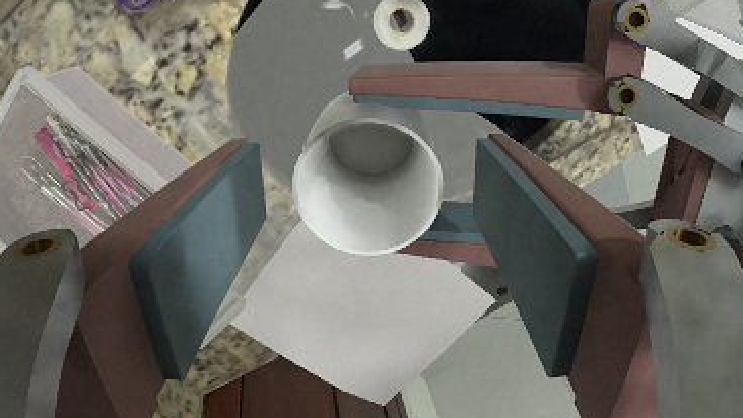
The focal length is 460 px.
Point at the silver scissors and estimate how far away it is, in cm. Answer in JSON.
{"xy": [126, 197], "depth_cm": 33.4}
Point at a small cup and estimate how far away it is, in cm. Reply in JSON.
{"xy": [366, 153], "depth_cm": 15.2}
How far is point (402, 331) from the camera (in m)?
0.46
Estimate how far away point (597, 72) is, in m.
0.10
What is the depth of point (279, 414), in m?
0.61
